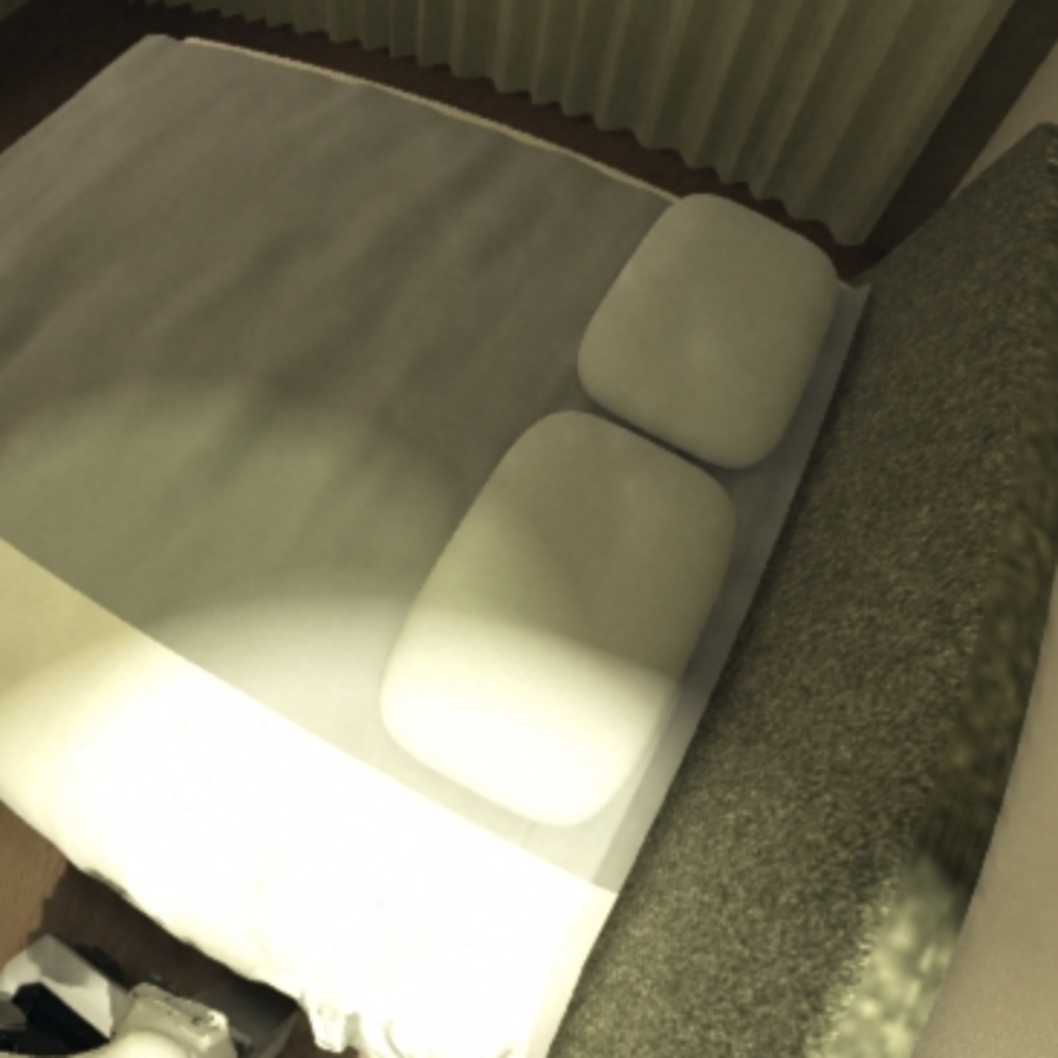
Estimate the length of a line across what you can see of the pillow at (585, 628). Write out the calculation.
True size ~ 40.4 cm
Opposite edges: (442, 558), (682, 677)
Apparent size = sqrt((682 - 442)**2 + (677 - 558)**2) = 268 px
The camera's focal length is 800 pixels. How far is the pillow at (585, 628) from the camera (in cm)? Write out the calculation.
Depth = focal length * true size / apparent size = 800 * 40.4 / 268 = 120.6 cm
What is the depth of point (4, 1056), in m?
0.606
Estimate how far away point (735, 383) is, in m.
1.343
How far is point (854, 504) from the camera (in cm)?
117.4
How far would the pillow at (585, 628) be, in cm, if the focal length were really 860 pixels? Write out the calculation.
Depth = focal length * true size / apparent size = 860 * 40.4 / 268 = 129.6 cm
